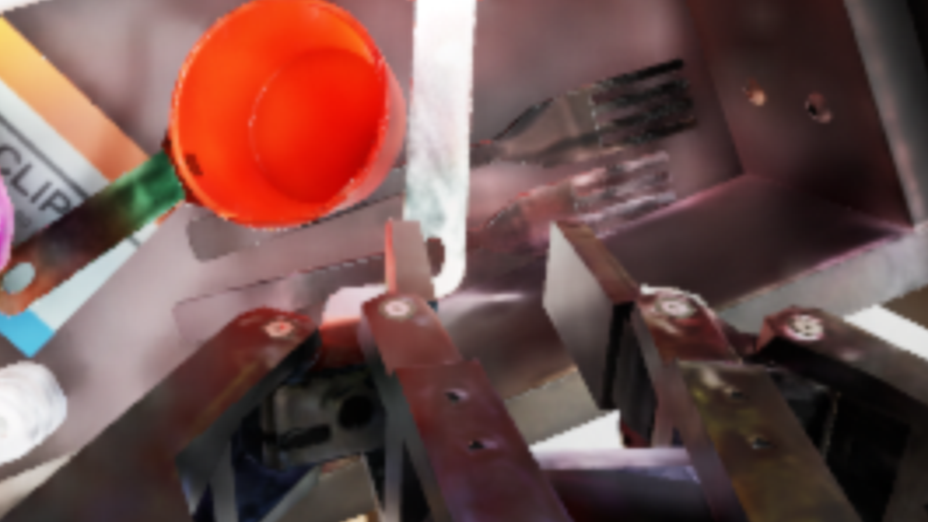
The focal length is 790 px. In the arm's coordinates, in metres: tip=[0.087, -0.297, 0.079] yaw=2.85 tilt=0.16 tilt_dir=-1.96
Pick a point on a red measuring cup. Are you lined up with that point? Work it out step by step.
Red measuring cup: at (295, 68)
Where the gripper would land: (459, 227)
Offset right in the picture ~ -0.043 m
Offset up in the picture ~ 0.038 m
Picture right, in the arm's axes = (cos(yaw), sin(yaw)) = (cos(2.85), sin(2.85)) = (-0.958, 0.287)
Picture up, in the arm's axes = (-sin(yaw), cos(yaw)) = (-0.287, -0.958)
Move = offset right * picture right + offset up * picture up = -0.043 * (-0.958, 0.287) + 0.038 * (-0.287, -0.958) = (0.030, -0.049) m
New position = tip + move = (0.087, -0.297) + (0.030, -0.049) = (0.117, -0.346) m
Distance to move = sqrt(0.030**2 + (-0.049)**2) = 0.057 m
Lined up (within 0.02 m)? 0.057 >= 0.02, so no
